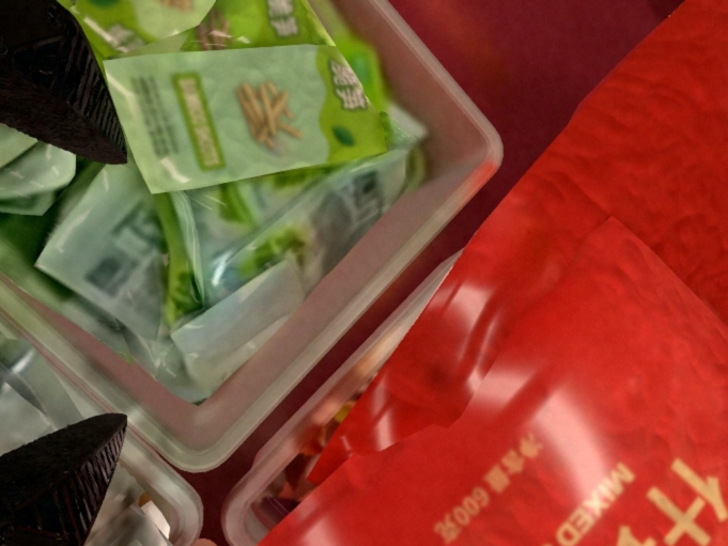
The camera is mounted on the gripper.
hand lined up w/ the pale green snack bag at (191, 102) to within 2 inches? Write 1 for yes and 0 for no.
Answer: 0
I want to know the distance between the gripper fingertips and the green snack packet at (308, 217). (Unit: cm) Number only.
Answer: 16.1
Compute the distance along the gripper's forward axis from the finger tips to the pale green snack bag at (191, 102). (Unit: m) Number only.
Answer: 0.081
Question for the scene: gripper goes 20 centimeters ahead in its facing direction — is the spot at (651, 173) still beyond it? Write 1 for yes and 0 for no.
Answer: 0
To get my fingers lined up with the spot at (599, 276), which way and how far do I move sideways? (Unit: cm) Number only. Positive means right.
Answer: 21.9
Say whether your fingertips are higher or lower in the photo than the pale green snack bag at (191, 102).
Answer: lower
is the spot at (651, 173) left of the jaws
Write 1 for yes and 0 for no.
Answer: 0
